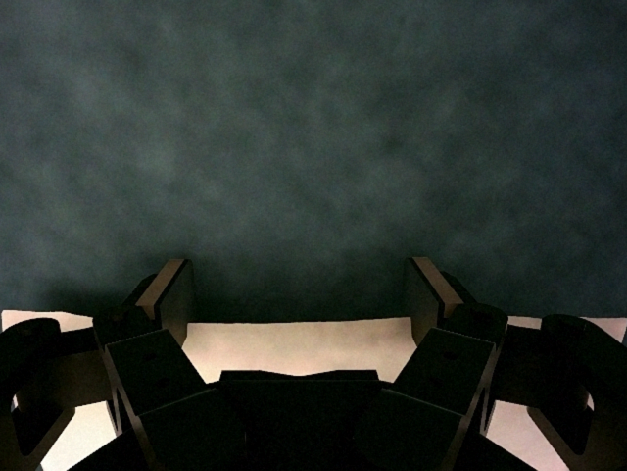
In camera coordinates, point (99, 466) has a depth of 6.5 cm.
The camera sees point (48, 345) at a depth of 9.7 cm.
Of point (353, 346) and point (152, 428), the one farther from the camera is point (353, 346).
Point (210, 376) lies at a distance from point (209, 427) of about 8.5 cm.
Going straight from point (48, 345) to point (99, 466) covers 4.3 cm.
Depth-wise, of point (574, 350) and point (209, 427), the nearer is point (209, 427).
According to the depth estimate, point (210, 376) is 14.2 cm from the camera.
